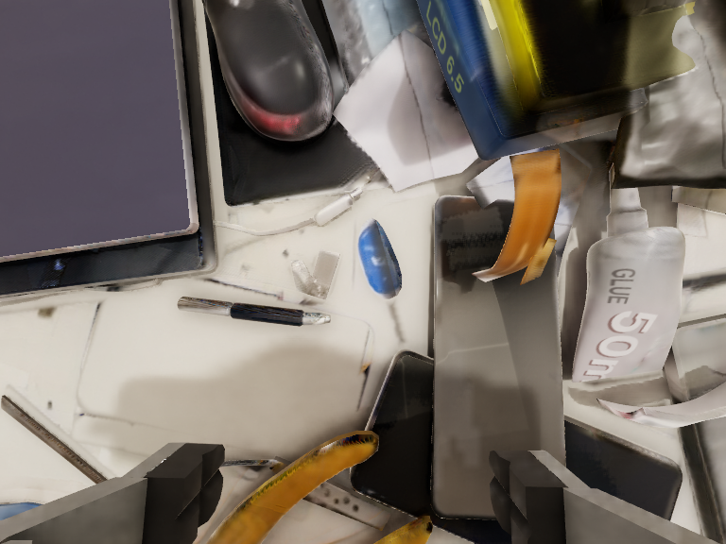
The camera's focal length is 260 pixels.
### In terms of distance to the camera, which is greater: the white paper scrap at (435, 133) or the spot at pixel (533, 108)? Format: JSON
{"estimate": "white paper scrap at (435, 133)"}

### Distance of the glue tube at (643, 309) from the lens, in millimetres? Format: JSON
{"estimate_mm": 118}

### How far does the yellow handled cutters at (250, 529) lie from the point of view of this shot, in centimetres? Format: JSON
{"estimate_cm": 12.6}

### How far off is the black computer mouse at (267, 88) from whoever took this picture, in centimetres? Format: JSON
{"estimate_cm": 12.5}

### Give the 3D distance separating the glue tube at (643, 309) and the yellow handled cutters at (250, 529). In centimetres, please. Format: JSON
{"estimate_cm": 21.2}

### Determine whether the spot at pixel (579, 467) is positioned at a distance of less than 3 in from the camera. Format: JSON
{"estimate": false}

